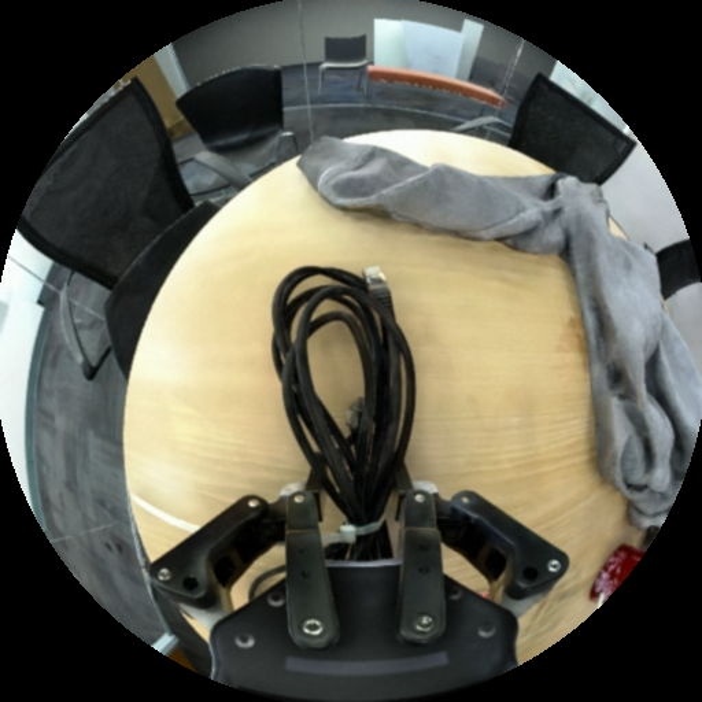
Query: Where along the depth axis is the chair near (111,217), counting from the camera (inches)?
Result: 14.7 inches or so.
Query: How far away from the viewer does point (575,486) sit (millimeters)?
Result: Roughly 133 millimeters.
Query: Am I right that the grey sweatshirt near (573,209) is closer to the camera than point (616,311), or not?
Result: No
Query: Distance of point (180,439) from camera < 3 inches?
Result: No
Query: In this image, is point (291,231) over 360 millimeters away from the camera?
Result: No
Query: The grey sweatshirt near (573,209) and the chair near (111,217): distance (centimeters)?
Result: My estimate is 95.9 centimeters.
